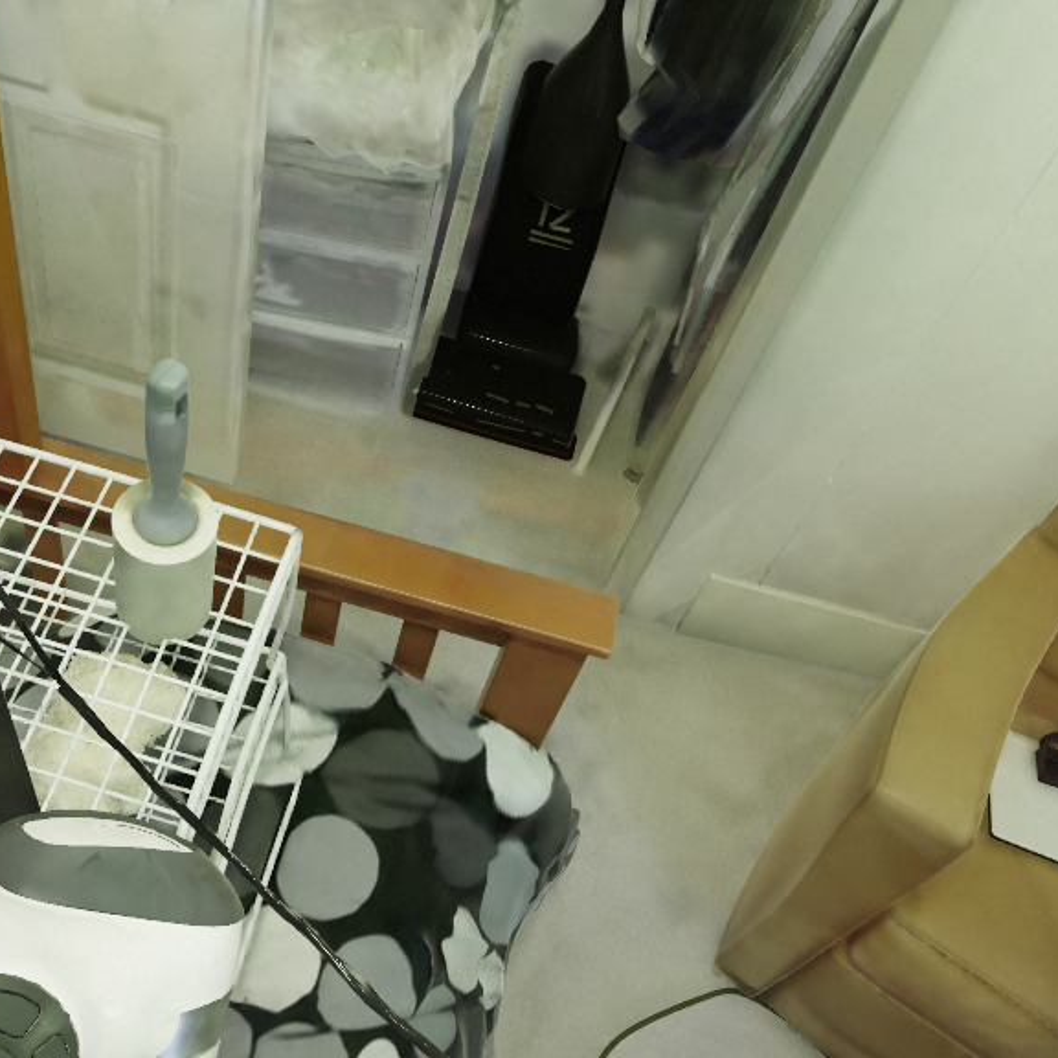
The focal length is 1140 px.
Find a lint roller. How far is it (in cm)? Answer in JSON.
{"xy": [179, 585], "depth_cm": 68.4}
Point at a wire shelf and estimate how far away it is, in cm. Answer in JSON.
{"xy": [232, 713], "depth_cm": 71.8}
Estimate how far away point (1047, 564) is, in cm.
165.8
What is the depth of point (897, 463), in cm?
183.6
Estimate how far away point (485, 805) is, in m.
1.134
